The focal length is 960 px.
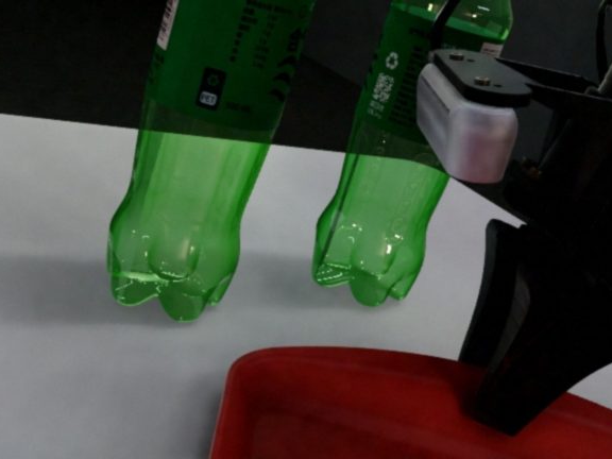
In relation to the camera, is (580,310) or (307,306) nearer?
(580,310)

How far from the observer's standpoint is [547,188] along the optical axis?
1.236ft

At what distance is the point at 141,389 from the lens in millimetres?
381

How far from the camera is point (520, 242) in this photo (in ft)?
1.362

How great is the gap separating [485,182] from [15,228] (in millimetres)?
260

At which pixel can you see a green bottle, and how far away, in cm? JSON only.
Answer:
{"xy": [181, 181], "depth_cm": 41.6}

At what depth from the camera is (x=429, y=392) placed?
411 mm

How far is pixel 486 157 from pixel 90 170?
0.334 meters

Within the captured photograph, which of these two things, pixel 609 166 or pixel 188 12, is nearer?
pixel 609 166

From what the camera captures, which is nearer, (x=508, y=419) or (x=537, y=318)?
(x=537, y=318)

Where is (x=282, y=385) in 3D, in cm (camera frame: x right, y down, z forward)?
(-1.0, 6.5, 39.8)

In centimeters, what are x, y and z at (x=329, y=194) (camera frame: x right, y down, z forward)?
(1.7, -2.5, 70.1)

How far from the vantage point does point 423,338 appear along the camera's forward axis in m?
0.514

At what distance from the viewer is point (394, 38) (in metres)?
0.489

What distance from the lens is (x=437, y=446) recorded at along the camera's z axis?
40.1 centimetres

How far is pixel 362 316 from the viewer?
1.693ft

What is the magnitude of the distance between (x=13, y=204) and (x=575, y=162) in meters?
0.297

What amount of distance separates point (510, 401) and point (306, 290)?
155mm
